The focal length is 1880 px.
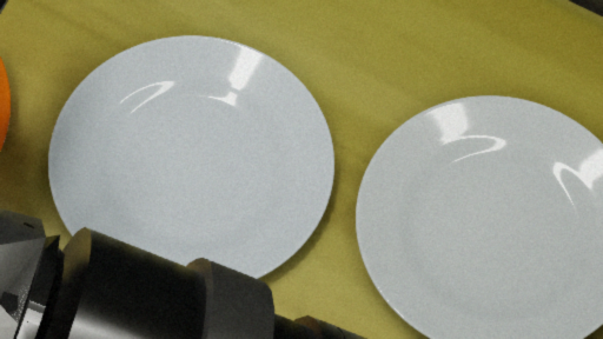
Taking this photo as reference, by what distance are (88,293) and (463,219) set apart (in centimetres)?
58.1

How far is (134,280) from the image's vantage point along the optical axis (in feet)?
1.30

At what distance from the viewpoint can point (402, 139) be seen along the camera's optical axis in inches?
37.91

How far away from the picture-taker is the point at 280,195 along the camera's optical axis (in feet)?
3.12

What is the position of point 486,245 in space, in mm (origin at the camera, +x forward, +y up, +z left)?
(948, -38, -93)

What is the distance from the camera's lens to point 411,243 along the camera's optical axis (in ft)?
3.10

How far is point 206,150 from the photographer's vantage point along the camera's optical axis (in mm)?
963

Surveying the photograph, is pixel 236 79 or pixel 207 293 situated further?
pixel 236 79

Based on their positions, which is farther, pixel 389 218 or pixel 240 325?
pixel 389 218

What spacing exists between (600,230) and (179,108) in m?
0.22

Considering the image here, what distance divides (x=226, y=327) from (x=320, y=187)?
55.7cm

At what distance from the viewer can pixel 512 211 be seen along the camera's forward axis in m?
0.96

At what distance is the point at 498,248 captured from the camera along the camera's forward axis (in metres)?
0.95

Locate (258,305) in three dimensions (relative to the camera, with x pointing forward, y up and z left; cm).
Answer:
(40.3, -2.9, 0.9)

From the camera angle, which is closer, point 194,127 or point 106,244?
point 106,244

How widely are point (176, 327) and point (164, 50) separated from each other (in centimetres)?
59.6

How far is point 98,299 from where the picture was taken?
15.24 inches

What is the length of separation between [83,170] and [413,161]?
0.17 meters

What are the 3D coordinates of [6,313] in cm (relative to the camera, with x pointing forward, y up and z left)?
(37.9, -2.9, 5.9)

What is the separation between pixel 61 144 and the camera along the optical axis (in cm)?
95.2

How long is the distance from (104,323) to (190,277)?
29 millimetres
